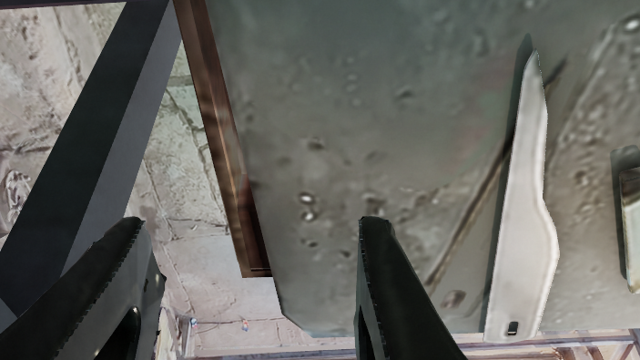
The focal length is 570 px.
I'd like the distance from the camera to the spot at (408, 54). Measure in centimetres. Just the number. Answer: 15.0
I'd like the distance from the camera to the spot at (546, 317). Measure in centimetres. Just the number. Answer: 23.6
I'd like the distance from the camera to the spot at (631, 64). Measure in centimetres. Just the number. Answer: 15.2
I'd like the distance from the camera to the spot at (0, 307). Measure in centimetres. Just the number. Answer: 23.8
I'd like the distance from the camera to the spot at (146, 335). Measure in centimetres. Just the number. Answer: 9.3
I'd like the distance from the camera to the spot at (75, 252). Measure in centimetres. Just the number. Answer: 34.2
